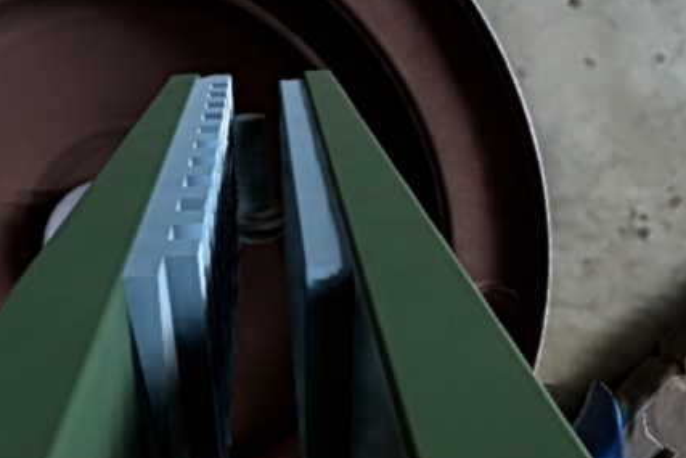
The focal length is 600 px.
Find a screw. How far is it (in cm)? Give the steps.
Position in the image: (254, 156)
Edges: (255, 114), (261, 242)
Span in the image = √((261 - 255)² + (242 - 114)²) = 128 px
Actual span ≈ 1.6 cm
Distance from the camera = focal length · actual span / span in the image = 600 · 1.6 / 128 = 7.5 cm
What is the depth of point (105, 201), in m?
0.042
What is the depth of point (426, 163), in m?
0.130
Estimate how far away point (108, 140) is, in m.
0.160
